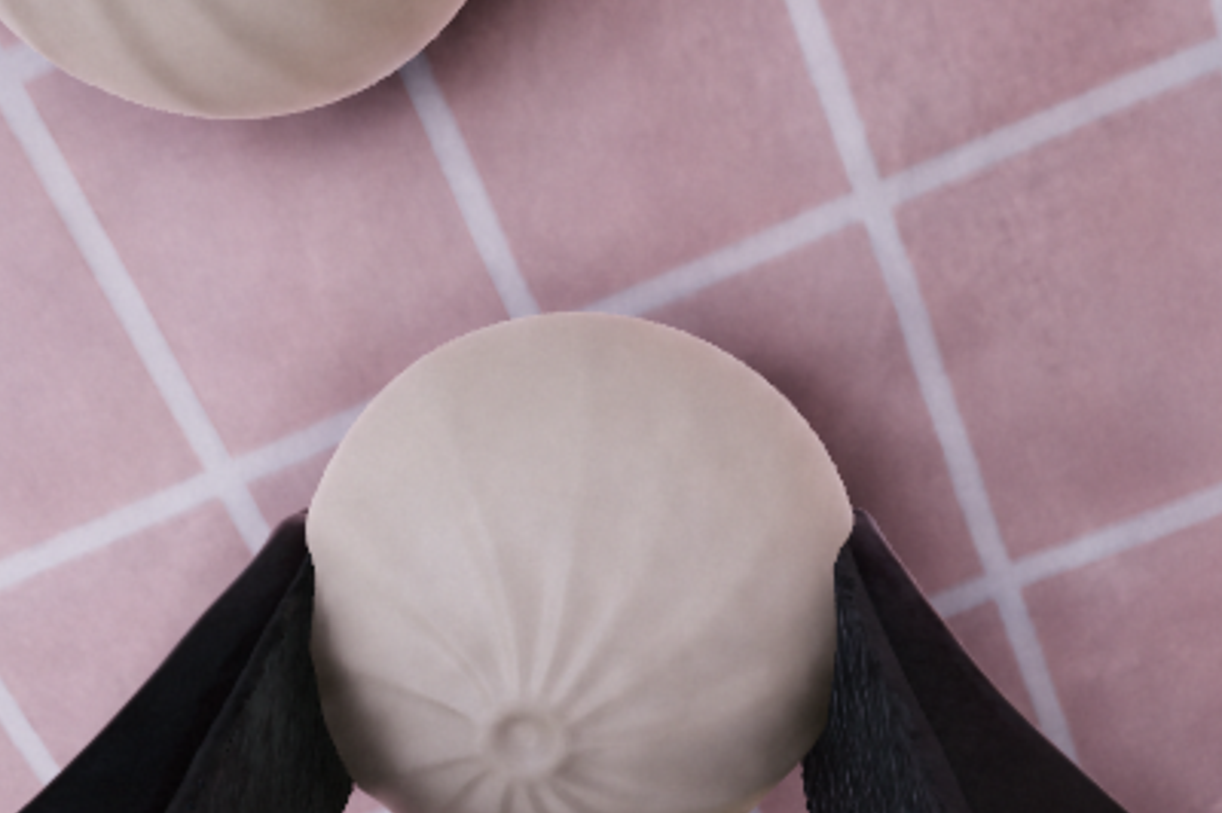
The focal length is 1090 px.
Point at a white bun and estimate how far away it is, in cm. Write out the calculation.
Location: (502, 508)
Edges: (315, 594), (834, 594)
Size in pixels = 834 - 315 = 519 px
Physical size ~ 4.1 cm
Distance from the camera = focal length * physical size / size in pixels = 1090 * 4.1 / 519 = 8.6 cm
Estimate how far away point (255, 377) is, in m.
0.121
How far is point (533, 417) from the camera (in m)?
0.083
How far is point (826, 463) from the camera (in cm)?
9.4
